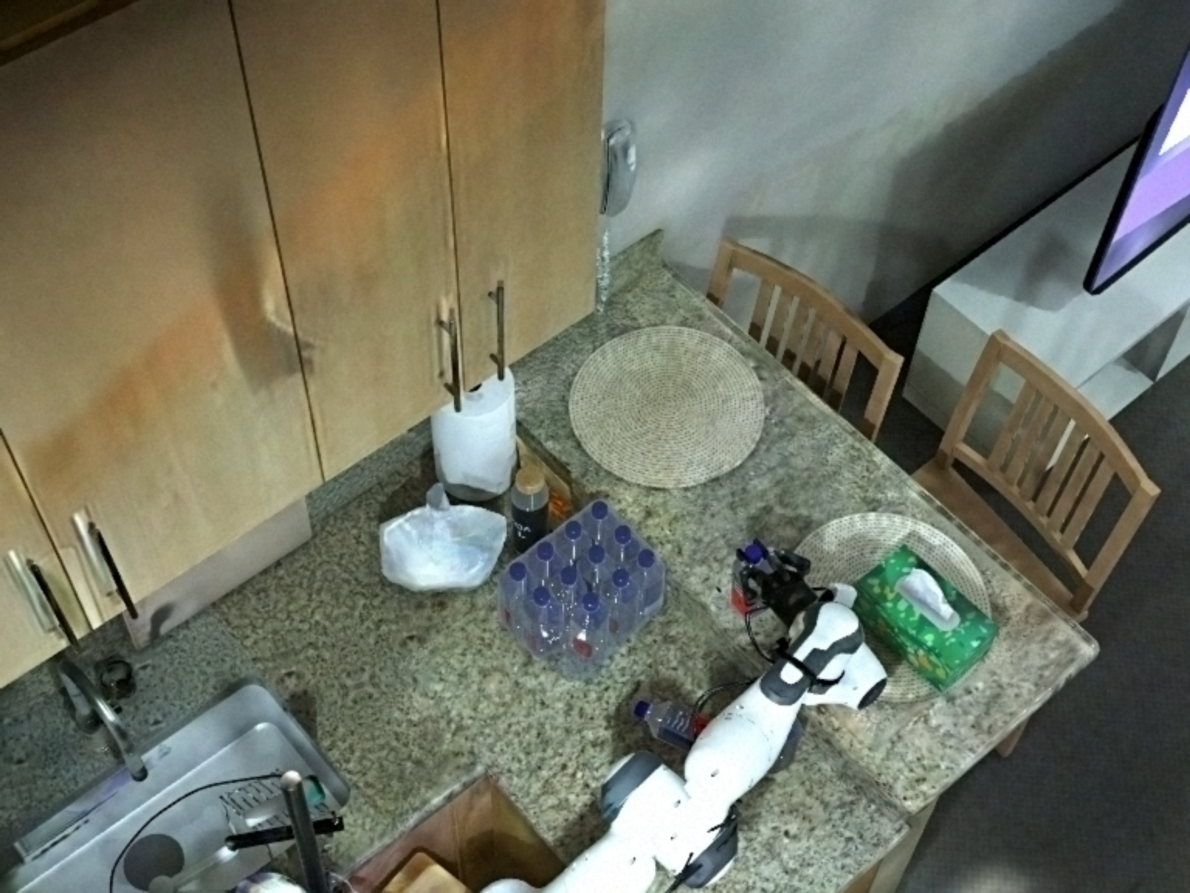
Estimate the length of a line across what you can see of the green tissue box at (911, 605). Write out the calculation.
Physical span ≈ 23.9 cm
Endpoints: (872, 570), (974, 663)
Apparent span = √((974 − 872)² + (663 − 570)²) = 138 px
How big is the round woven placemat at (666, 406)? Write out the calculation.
Physical span ≈ 38.4 cm
Endpoints: (569, 406), (765, 406)
Apparent span = 765 − 569 = 196 px
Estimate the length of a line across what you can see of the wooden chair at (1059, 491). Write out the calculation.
Physical span ≈ 46.0 cm
Endpoints: (957, 401), (1124, 548)
Apparent span = √((1124 − 957)² + (548 − 401)²) = 222 px
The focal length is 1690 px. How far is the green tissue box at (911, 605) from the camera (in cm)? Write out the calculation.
Depth = focal length × physical span ÷ apparent span = 1690 × 23.9 ÷ 138 = 292.7 cm
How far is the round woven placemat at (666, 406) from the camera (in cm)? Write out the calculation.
Depth = focal length × physical span ÷ apparent span = 1690 × 38.4 ÷ 196 = 331.1 cm
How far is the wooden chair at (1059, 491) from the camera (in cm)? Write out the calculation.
Depth = focal length × physical span ÷ apparent span = 1690 × 46.0 ÷ 222 = 350.2 cm
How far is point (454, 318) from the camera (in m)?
2.51
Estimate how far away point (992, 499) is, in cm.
438.4
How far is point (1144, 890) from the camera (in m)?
3.79
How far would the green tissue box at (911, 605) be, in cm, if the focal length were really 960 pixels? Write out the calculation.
Depth = focal length × physical span ÷ apparent span = 960 × 23.9 ÷ 138 = 166.3 cm
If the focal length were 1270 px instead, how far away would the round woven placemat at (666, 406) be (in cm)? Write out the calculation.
Depth = focal length × physical span ÷ apparent span = 1270 × 38.4 ÷ 196 = 248.8 cm
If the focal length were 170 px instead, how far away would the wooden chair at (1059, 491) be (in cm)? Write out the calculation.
Depth = focal length × physical span ÷ apparent span = 170 × 46.0 ÷ 222 = 35.2 cm
